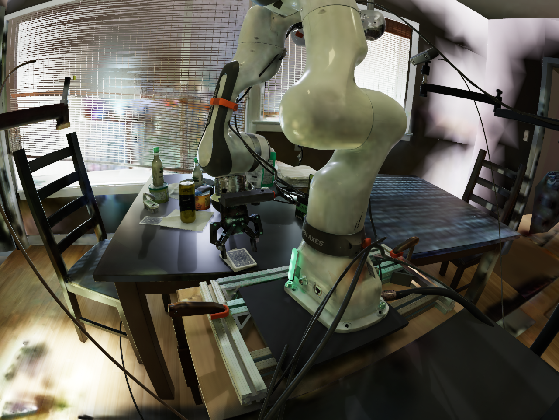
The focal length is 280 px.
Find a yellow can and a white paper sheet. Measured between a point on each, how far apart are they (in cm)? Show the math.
Yellow can: at (186, 197), depth ≈ 91.9 cm
White paper sheet: at (195, 226), depth ≈ 94.4 cm
Gap across the image ≈ 10.1 cm
Depth gap = 94.4 − 91.9 = 2.5 cm
Straight-line distance = √(gap across the image² + depth gap²) = √(10.1² + 2.5²) = 10.4 cm
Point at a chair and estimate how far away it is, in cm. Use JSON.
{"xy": [74, 278], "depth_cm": 100.4}
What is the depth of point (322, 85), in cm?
37.1
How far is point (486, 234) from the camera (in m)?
1.04
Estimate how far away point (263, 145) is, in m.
0.66
